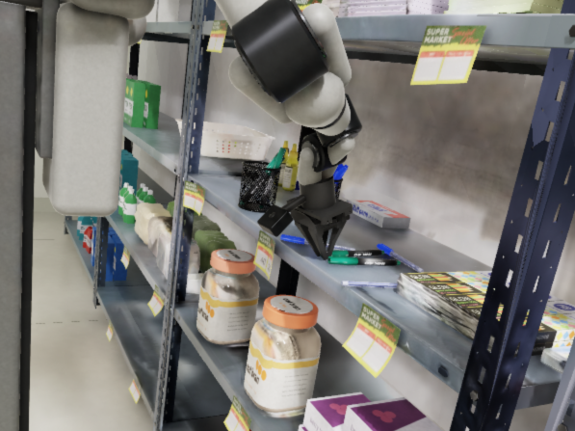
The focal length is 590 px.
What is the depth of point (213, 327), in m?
1.469
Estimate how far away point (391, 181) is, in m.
1.526
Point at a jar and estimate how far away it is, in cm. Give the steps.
Location: (288, 355)
Opposite edges: (273, 412), (288, 328)
Size in pixels = √((288 - 273)² + (412 - 328)²) = 85 px
Physical size ≈ 18.0 cm
Distance = focal length × physical size / size in pixels = 590 × 18.0 / 85 = 124.9 cm
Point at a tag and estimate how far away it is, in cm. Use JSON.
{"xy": [433, 62], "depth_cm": 69.0}
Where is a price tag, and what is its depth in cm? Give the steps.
Location: (376, 333)
Opposite edges: (357, 360), (385, 318)
Size in pixels = √((385 - 357)² + (360 - 318)²) = 50 px
Physical size ≈ 7.3 cm
Distance = focal length × physical size / size in pixels = 590 × 7.3 / 50 = 86.1 cm
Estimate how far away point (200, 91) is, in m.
1.547
